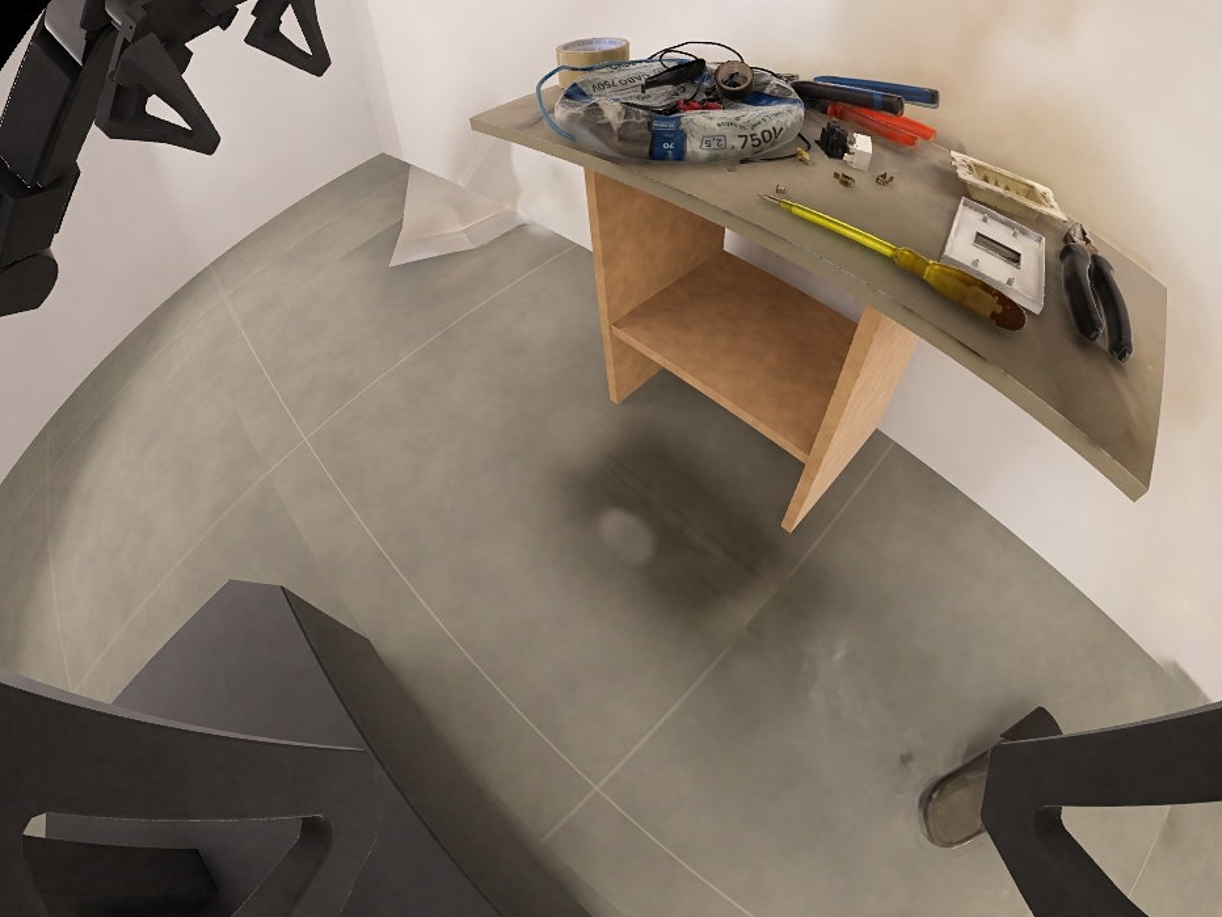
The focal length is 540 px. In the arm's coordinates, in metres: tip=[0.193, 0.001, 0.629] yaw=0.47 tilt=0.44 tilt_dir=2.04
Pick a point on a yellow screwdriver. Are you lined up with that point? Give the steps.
Yellow screwdriver: pixel (1007, 315)
Going straight down, the gripper lands at: (667, 780)
Gap right in the image ≈ 0.215 m
Gap up in the image ≈ 0.249 m
Image right, in the arm's axes = (cos(yaw), sin(yaw)) = (cos(0.47), sin(0.47)) = (0.892, 0.453)
Image up, in the arm's axes = (-sin(yaw), cos(yaw)) = (-0.453, 0.892)
Move = gap right × image right + gap up × image up = 0.215 × (0.892, 0.453) + 0.249 × (-0.453, 0.892) = (0.079, 0.320) m
New position = tip + move = (0.193, 0.001) + (0.079, 0.320) = (0.272, 0.321) m
Length of the move = √(0.079² + 0.320²) = 0.330 m
Lined up (within 0.02 m)? 0.330 ≥ 0.02, so no
